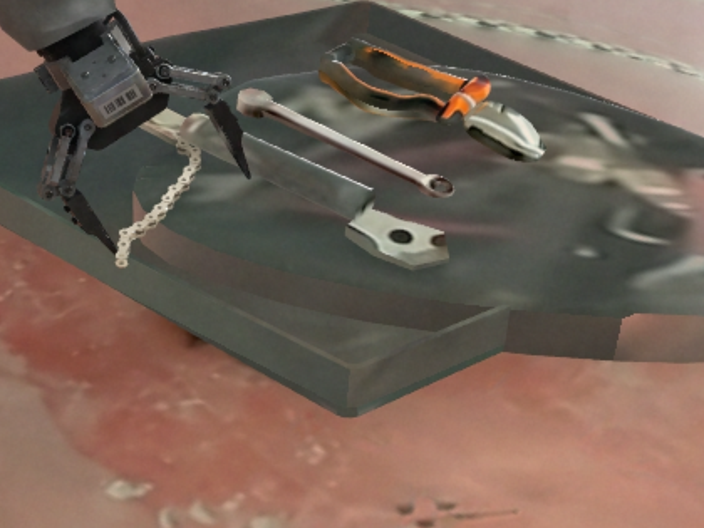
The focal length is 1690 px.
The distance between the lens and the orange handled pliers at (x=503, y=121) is 1.33 meters.
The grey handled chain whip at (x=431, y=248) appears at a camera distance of 1.20 meters.
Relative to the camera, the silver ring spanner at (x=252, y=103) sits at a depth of 1.33 meters.
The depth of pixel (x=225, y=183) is 1.26 meters.
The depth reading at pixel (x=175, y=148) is 1.30 meters.
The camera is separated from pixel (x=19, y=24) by 1.11 meters.
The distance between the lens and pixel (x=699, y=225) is 1.26 meters.
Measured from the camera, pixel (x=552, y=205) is 1.26 meters away.
